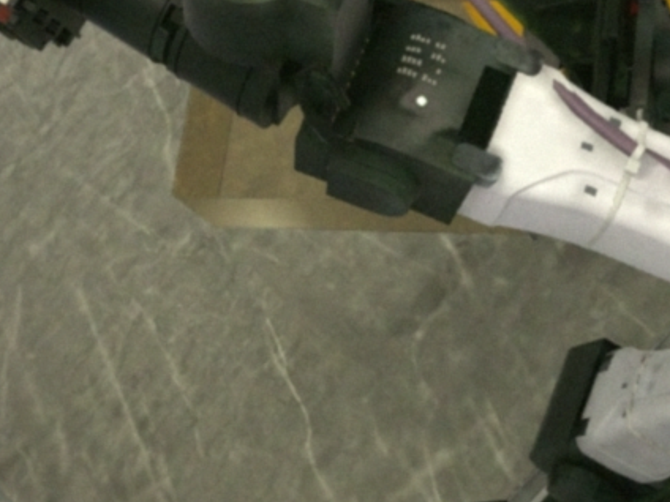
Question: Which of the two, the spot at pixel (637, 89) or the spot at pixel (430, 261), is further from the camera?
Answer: The spot at pixel (430, 261)

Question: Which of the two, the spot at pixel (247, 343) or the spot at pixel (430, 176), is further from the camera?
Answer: The spot at pixel (247, 343)

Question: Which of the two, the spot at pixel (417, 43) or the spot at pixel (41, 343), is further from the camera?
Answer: The spot at pixel (41, 343)

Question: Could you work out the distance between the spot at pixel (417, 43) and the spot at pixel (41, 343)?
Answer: Approximately 58.8 centimetres

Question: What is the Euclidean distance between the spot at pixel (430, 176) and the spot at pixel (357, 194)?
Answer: Approximately 3.4 centimetres

